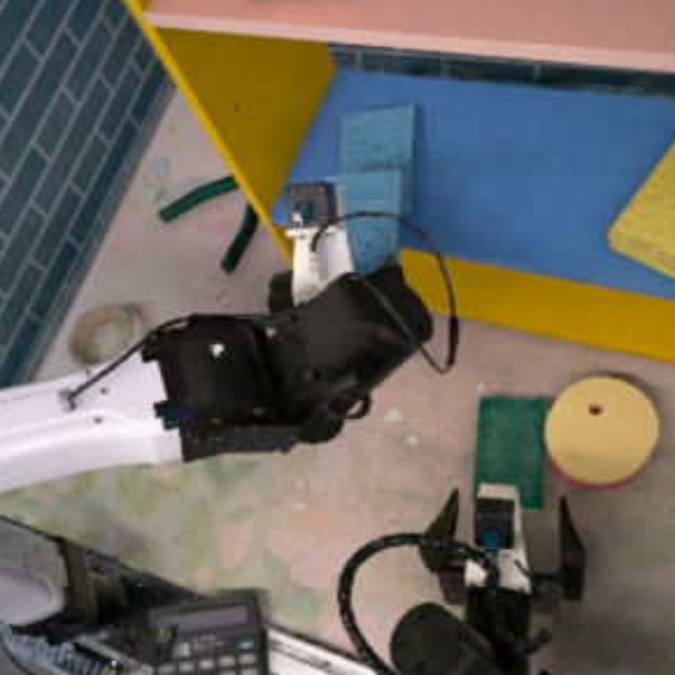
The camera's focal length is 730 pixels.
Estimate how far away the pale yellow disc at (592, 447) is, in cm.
71.7
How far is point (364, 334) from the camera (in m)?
0.43
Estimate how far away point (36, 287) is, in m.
1.01
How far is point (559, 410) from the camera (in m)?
0.72
